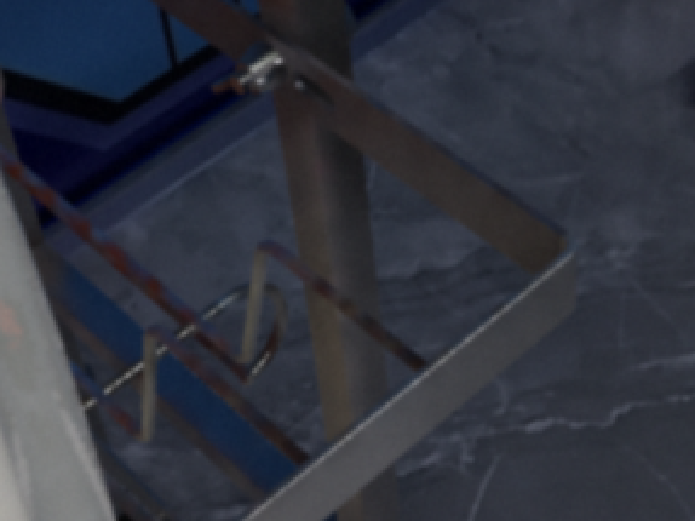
Between the surface at (197, 391) and the surface at (47, 325), what's the distance? Give it in inches. Answer: 16.6 inches
Between the surface at (257, 386) and the surface at (519, 102), what's the distance? Give it in inches. Answer: 7.2 inches
Between the surface at (635, 321) and the surface at (558, 132), what's the distance? Give it in inches. Answer: 4.2 inches
How far back from the lens is the surface at (257, 386)? Give it in inches. Answer: 27.3 inches
hey which is further back, the surface at (47, 325) or the surface at (635, 321) Answer: The surface at (635, 321)
depth from camera for the surface at (519, 102)
Give it in inches. Answer: 31.0 inches
Which one is deeper in the image, the surface at (197, 391) or the surface at (589, 18)? Answer: The surface at (589, 18)
Camera-to-surface at (558, 132) range? Give it in inches. Answer: 30.4 inches
